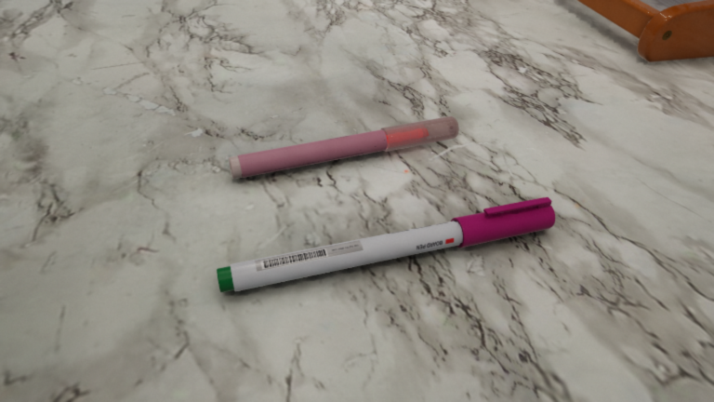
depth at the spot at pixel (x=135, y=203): 216 millimetres
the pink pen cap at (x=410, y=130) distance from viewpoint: 249 millimetres
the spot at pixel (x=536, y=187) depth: 241 millimetres
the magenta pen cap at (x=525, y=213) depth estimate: 206 millimetres
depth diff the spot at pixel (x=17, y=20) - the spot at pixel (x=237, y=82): 49 millimetres
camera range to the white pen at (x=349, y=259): 187 millimetres
